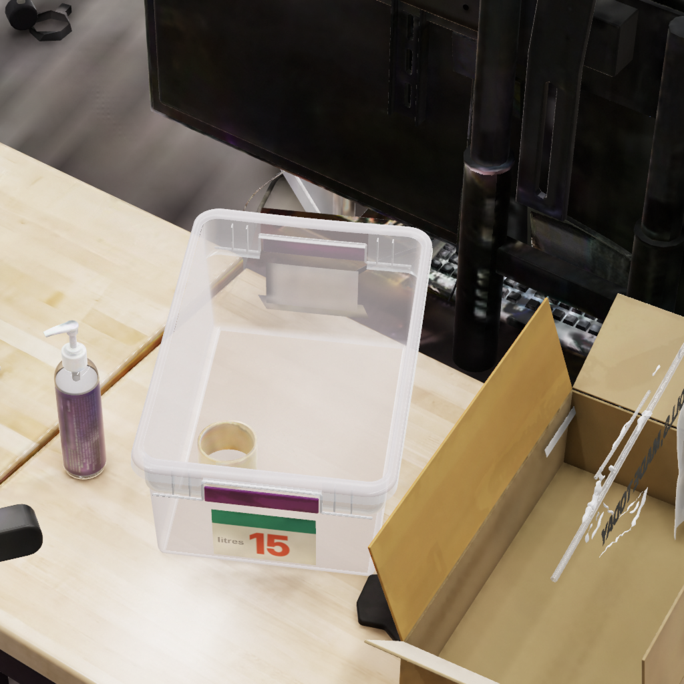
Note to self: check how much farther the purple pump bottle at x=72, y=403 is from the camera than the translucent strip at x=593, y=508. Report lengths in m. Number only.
0.44

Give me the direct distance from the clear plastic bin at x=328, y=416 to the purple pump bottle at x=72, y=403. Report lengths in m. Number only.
0.31

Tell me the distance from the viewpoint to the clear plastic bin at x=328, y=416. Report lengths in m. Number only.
2.41

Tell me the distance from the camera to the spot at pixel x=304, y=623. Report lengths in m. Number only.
2.20

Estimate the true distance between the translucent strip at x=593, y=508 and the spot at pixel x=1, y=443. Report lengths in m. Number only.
0.82

